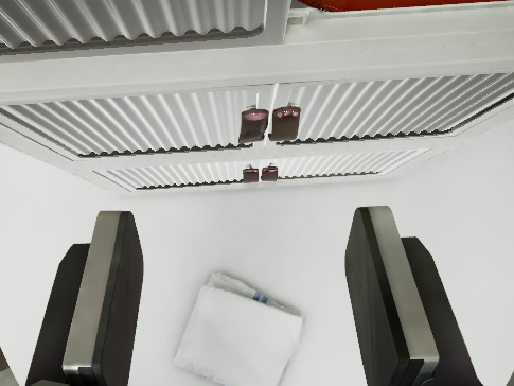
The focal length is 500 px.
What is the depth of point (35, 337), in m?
0.80
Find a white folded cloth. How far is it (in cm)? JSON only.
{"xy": [258, 354], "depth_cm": 77.5}
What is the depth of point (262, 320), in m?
0.78
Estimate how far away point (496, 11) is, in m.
0.25
